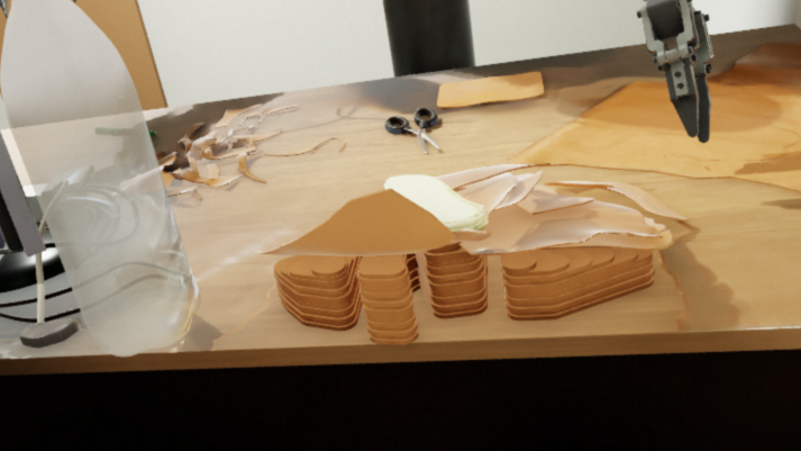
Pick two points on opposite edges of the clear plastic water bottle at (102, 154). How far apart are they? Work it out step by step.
Real size ≈ 9.5 cm
Edge pixels: (30, 178), (151, 138)
Size in pixels = √((151 − 30)² + (178 − 138)²) = 127 px
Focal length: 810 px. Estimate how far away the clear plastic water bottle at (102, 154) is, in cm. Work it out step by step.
Distance = focal length × real size / size in pixels = 810 × 9.5 / 127 = 60.6 cm
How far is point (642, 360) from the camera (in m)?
0.62
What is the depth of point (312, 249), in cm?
59.4
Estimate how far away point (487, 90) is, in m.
1.04
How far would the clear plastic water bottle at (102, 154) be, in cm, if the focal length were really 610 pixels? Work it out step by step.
Distance = focal length × real size / size in pixels = 610 × 9.5 / 127 = 45.6 cm
